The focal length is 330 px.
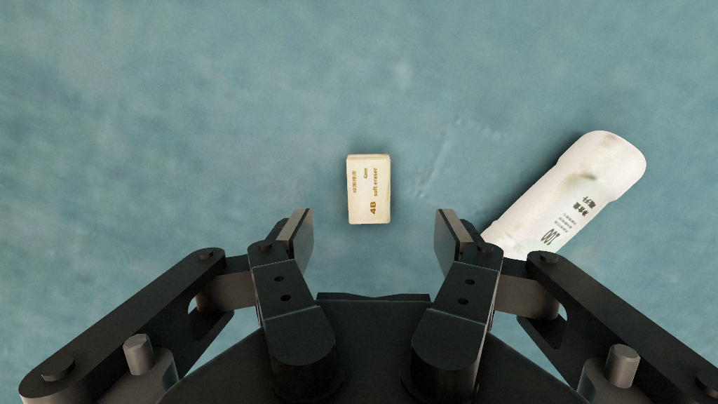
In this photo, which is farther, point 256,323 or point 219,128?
point 256,323

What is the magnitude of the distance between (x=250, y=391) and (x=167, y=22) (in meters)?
0.21

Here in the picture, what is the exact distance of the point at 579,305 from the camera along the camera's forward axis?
85 mm

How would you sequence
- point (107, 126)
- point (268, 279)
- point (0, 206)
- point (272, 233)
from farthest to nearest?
point (0, 206) → point (107, 126) → point (272, 233) → point (268, 279)

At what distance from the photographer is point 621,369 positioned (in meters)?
0.07

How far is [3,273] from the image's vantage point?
0.836 feet

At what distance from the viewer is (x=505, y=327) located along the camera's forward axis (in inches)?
10.10

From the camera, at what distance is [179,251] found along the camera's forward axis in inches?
9.57

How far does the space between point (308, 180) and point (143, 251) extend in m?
0.14

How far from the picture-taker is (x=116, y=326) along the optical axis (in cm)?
7.8

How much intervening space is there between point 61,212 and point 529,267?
0.29 m

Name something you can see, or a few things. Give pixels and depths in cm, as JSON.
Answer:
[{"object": "cream eraser block", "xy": [371, 183], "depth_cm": 20.7}, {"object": "white bottle", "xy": [568, 199], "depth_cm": 18.4}]

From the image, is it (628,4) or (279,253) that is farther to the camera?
(628,4)

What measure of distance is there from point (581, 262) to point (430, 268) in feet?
0.35

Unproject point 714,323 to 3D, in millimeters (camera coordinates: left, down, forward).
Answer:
(-265, 91, 249)

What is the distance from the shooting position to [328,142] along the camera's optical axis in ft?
0.70

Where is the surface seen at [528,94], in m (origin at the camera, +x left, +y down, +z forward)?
(-0.101, -0.064, 0.198)

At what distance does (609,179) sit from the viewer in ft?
0.58
